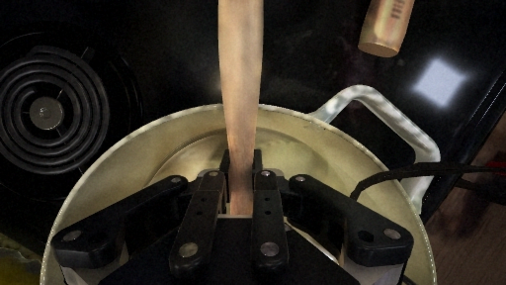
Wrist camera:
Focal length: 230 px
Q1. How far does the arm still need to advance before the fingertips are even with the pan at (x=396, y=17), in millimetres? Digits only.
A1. 59

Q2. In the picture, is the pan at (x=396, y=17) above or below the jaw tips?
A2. above

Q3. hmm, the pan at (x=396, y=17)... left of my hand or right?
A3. right

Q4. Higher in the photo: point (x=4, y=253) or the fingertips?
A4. the fingertips

